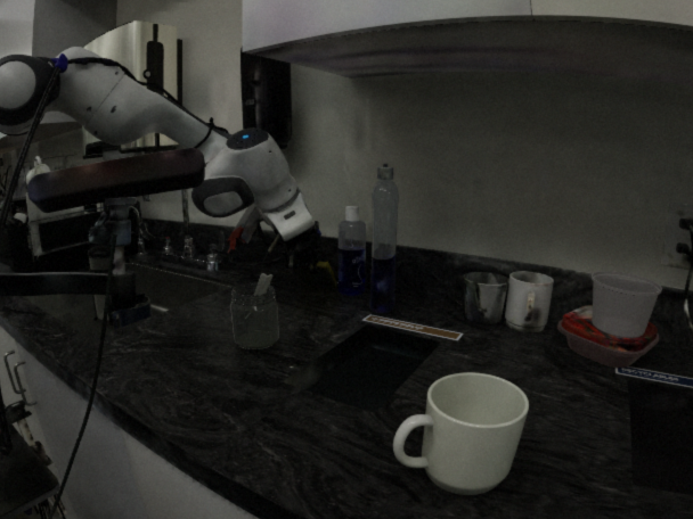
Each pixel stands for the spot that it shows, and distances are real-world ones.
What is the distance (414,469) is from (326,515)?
0.342ft

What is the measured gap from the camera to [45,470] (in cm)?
46.7

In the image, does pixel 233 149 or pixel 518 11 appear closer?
pixel 518 11

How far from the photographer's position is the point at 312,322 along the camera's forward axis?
76.5cm

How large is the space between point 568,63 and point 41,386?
1.122 meters

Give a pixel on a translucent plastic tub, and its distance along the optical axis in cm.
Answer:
(614, 309), 57.1 cm

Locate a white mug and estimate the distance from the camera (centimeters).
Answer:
(453, 451), 33.9 centimeters

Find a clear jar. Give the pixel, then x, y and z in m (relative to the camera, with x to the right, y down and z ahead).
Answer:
(258, 313), at (-0.130, 0.080, 0.632)

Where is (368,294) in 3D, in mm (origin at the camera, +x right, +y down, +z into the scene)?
(47, 73, 923)

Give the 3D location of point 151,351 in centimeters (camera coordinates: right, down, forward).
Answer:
(-30.8, 14.4, 63.0)

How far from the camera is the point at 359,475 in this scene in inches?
15.12

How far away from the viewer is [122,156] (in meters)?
1.128

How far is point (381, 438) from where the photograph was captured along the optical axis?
44.2 centimetres

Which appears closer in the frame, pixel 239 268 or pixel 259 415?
pixel 259 415

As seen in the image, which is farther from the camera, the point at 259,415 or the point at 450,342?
the point at 450,342

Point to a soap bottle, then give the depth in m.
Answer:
(347, 257), 0.886 m

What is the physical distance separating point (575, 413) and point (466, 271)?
40.8 centimetres

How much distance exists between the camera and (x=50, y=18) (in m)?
1.048

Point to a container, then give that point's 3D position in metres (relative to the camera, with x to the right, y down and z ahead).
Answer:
(581, 337), at (0.365, 0.116, 0.602)

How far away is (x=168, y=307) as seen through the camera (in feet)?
3.834

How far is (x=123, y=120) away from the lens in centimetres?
58.6

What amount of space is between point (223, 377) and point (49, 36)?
1297 mm
